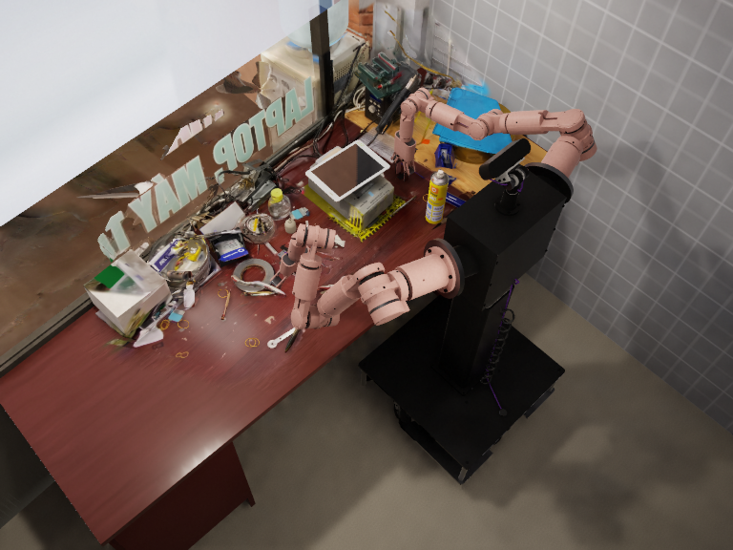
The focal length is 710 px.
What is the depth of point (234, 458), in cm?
229.4
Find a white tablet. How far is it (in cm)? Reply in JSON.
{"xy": [362, 164], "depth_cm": 248.2}
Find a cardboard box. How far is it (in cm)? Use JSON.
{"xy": [118, 300], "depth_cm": 220.4}
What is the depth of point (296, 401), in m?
2.971
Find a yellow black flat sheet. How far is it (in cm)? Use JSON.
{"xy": [400, 200], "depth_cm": 261.6}
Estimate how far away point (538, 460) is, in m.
2.848
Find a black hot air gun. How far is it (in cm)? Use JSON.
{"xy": [405, 93], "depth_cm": 266.7}
